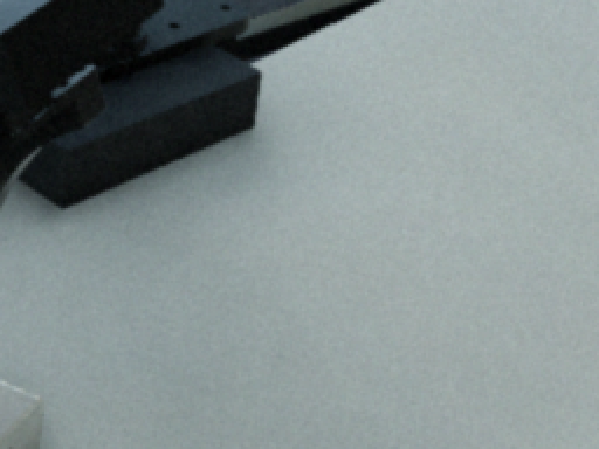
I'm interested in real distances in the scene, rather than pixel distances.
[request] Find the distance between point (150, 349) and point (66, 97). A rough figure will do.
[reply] 18 centimetres
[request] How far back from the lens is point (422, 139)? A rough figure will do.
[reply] 94 centimetres
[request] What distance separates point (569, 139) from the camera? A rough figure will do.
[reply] 97 centimetres
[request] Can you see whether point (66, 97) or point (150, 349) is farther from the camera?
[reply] point (150, 349)
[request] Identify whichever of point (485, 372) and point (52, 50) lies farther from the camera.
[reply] point (485, 372)
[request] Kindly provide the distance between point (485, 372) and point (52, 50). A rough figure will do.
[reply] 32 centimetres
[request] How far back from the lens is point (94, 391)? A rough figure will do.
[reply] 72 centimetres
